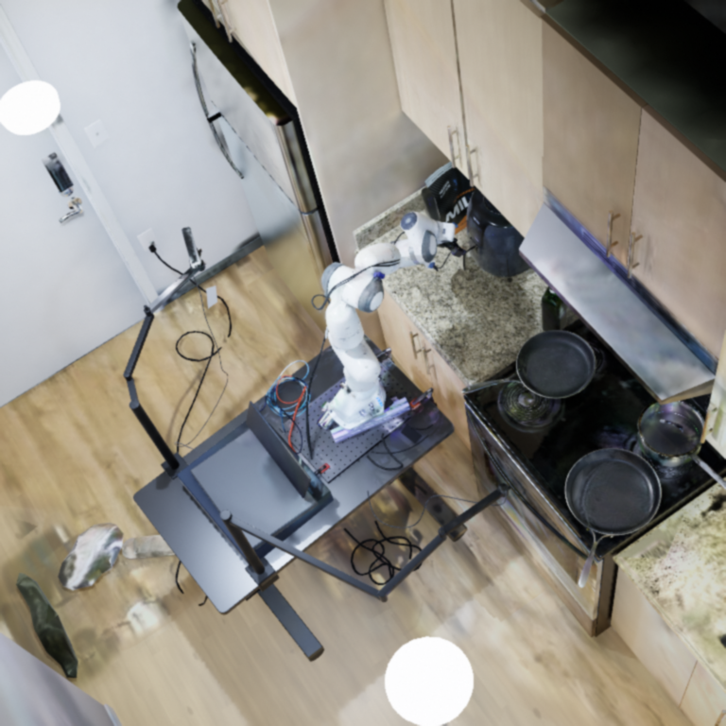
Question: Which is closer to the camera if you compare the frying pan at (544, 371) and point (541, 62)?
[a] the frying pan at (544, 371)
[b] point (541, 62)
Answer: [b]

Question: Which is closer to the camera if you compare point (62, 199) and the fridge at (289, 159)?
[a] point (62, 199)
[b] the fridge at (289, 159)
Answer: [b]

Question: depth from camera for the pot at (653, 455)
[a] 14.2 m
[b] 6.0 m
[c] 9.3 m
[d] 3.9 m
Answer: [d]

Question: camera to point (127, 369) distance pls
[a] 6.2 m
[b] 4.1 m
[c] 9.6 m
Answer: [b]

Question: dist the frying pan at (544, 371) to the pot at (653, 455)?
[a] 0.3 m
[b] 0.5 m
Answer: [b]

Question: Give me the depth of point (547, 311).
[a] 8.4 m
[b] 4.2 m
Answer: [b]

